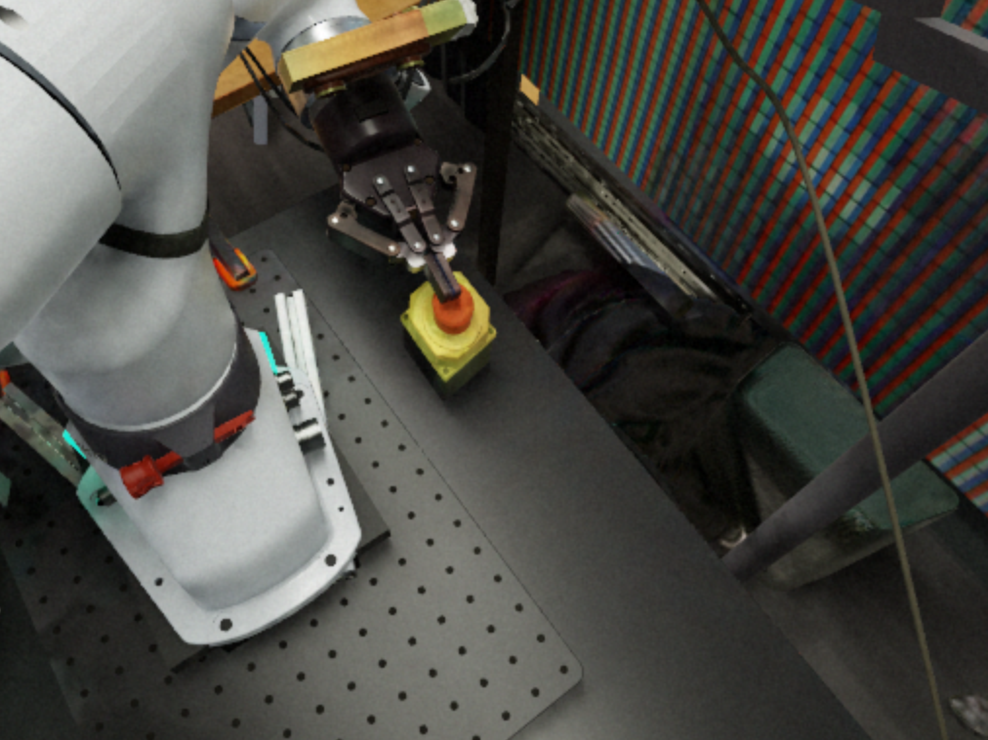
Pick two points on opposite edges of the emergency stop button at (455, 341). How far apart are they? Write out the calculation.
Real size ≈ 8.9 cm
Opposite edges: (416, 289), (478, 371)
Size in the image = √((478 − 416)² + (371 − 289)²) = 103 px
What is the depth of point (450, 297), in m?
0.595
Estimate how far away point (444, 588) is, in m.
0.589
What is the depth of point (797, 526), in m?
0.674
